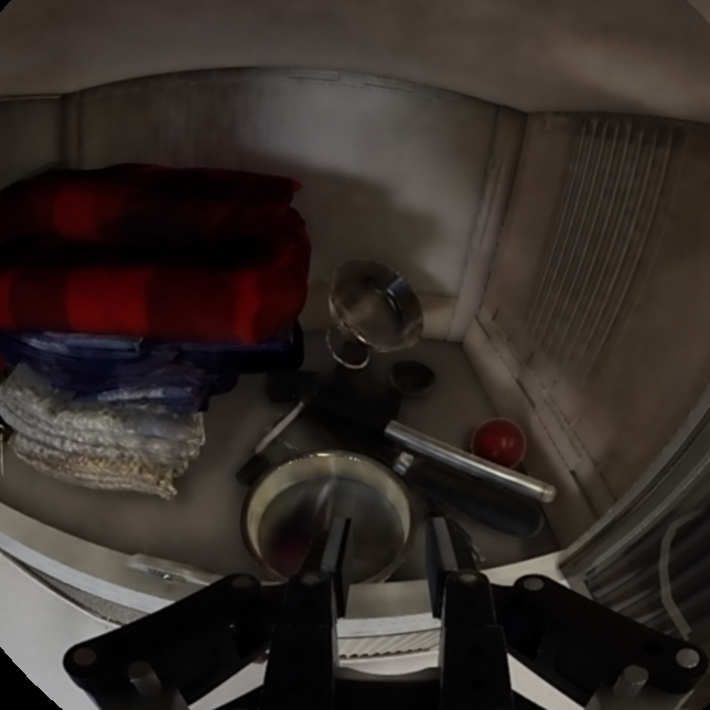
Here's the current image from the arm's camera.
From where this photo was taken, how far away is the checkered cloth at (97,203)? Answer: Depth: 11.8 centimetres.
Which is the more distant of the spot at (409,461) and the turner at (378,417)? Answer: The turner at (378,417), I'd say.
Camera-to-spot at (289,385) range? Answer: Depth: 27.7 centimetres.
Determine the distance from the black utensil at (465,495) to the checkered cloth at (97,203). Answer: It's about 24.4 centimetres.
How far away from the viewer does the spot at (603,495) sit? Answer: 15.2 centimetres, roughly.
